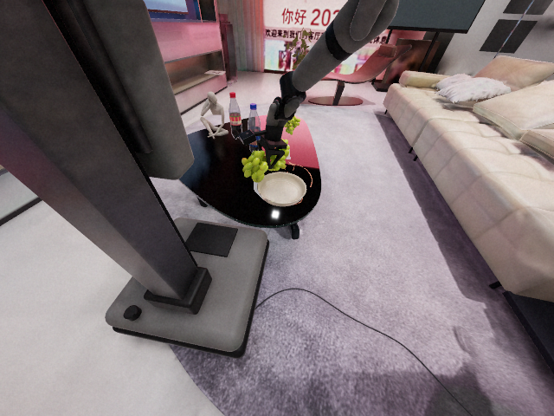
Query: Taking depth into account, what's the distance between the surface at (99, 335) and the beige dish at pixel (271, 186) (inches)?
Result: 34.9 inches.
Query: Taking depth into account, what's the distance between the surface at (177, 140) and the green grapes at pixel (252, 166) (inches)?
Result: 10.2 inches.
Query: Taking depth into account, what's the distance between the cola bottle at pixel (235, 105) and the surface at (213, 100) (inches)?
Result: 5.2 inches.
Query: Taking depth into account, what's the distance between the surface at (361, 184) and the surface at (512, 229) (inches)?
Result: 31.1 inches.
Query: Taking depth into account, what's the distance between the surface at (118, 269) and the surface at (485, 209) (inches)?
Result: 74.1 inches.
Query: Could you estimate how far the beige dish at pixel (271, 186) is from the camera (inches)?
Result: 30.9 inches.
